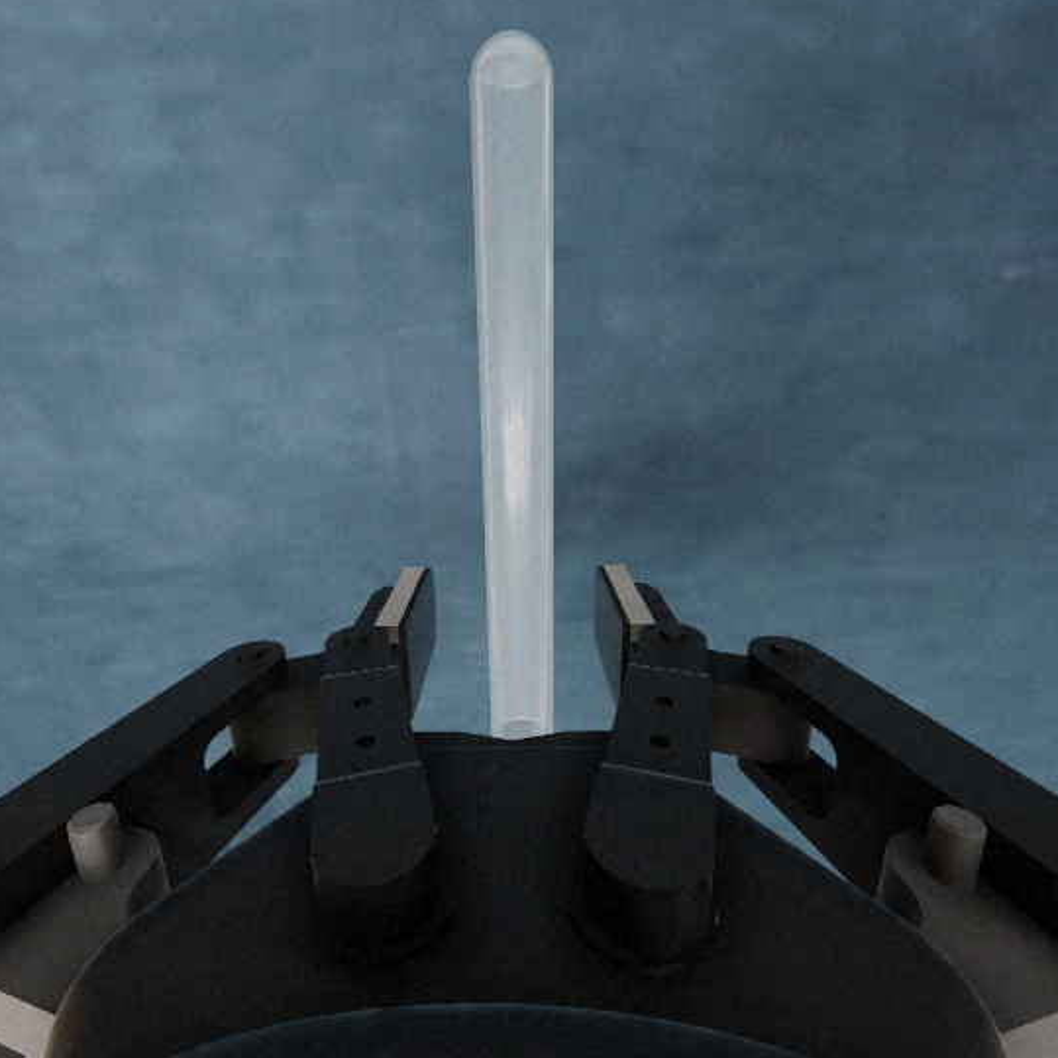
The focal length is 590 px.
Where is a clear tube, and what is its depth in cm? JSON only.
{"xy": [515, 59], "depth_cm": 13.7}
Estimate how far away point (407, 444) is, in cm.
18.5
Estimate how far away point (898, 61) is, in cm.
15.2
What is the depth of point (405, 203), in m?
0.166
